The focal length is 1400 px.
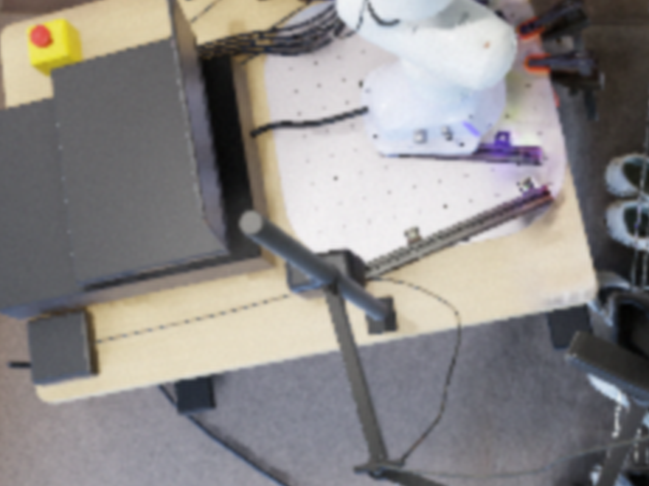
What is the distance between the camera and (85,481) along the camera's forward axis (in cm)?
311.6

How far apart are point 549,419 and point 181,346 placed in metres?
0.95

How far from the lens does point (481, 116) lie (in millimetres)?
2140

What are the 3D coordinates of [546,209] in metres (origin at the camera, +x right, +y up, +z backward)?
(0.334, 0.053, -2.181)

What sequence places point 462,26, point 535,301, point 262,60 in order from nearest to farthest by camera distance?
point 462,26, point 535,301, point 262,60

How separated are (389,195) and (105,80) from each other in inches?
19.38

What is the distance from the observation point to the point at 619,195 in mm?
2963

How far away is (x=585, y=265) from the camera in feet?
7.08

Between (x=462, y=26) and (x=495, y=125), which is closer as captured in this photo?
(x=462, y=26)

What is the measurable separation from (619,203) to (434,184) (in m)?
0.77

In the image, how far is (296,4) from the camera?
2.34m

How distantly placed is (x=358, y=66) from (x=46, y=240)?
585 millimetres

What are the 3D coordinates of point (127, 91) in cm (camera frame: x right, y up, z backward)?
(-31.6, 24.4, -222.3)

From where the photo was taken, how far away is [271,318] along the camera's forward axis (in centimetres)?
225.0

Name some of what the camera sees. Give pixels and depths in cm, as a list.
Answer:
- dark grey equipment (122, 186): 219.3 cm

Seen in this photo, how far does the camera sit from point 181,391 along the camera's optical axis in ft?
9.73

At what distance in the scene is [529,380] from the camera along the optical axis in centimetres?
293.8

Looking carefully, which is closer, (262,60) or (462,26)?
(462,26)
